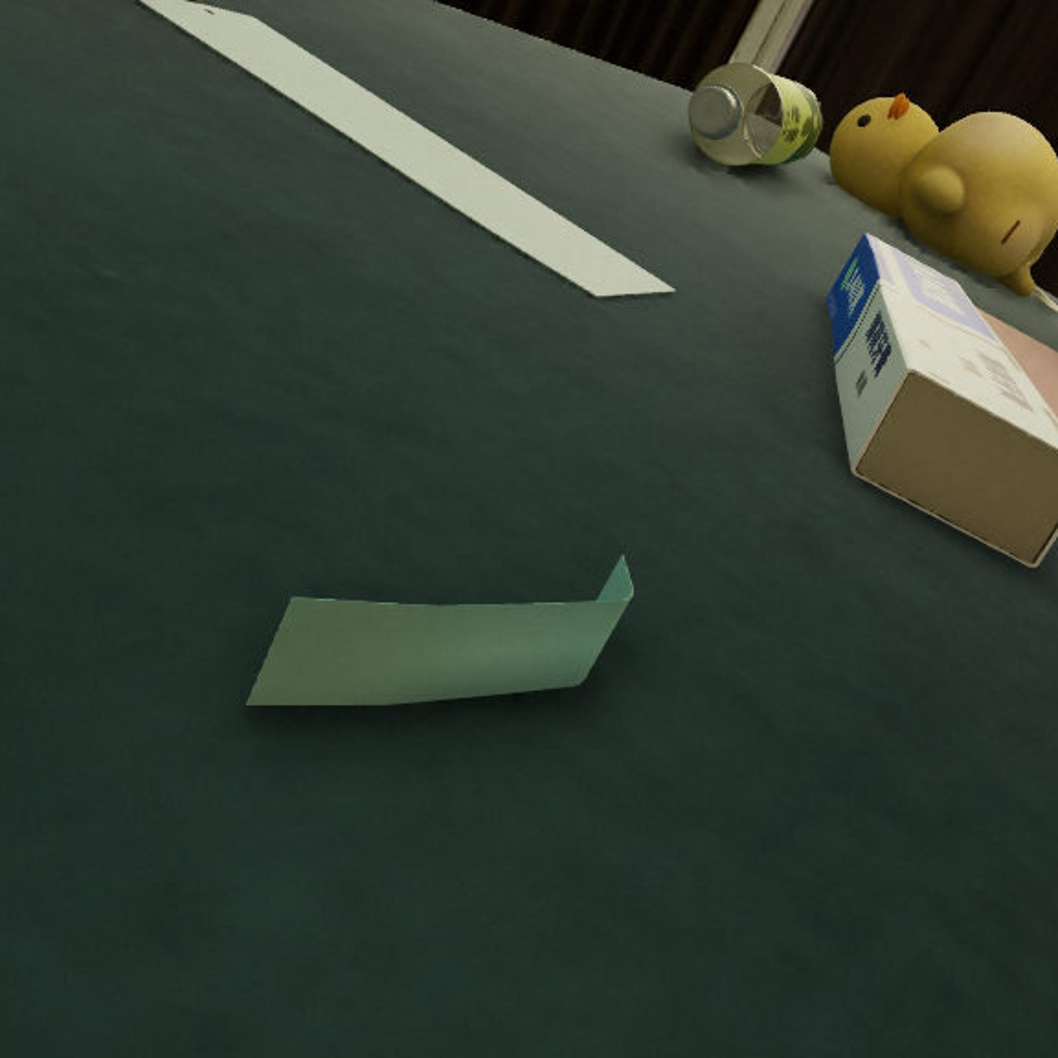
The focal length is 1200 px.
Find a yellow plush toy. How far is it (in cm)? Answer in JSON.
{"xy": [998, 162], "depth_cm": 89.4}
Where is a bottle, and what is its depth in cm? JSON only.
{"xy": [788, 107], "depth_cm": 76.8}
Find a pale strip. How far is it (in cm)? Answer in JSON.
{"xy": [570, 634], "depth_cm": 18.2}
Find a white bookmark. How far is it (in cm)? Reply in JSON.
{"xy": [302, 68], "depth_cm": 44.3}
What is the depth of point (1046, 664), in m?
0.30
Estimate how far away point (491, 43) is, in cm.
73.5
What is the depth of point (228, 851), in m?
0.13
